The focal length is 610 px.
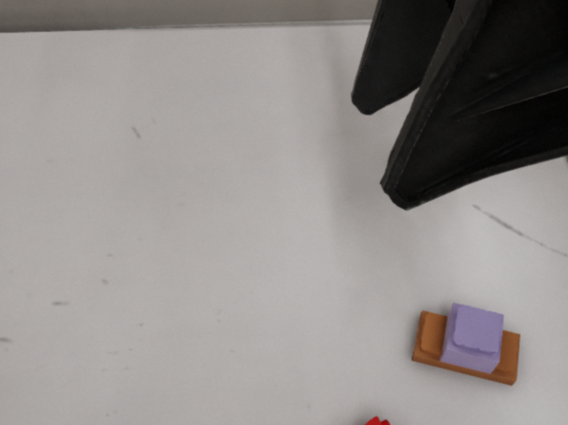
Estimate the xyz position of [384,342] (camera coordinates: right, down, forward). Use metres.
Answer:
(0.064, 0.083, 0.379)

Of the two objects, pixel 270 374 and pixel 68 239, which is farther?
pixel 68 239

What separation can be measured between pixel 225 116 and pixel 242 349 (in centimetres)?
20.1

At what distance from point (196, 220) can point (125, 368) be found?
0.370 feet

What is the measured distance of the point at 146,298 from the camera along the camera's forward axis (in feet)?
1.31

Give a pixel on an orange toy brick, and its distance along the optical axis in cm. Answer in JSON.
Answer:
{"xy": [429, 354], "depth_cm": 36.2}

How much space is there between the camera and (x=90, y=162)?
46.7cm

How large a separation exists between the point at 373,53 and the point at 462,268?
21.6 cm

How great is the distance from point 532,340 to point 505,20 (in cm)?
27.4

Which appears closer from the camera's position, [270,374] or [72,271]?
[270,374]

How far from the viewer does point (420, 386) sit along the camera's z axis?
0.36 metres

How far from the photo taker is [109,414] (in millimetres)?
357

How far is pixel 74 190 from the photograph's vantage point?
0.45 m

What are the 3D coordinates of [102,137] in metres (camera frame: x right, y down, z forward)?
(-0.137, -0.057, 0.482)

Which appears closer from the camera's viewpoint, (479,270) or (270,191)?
(479,270)

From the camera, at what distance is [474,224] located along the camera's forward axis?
430 mm

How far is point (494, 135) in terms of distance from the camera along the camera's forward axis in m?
0.18

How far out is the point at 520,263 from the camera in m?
0.41
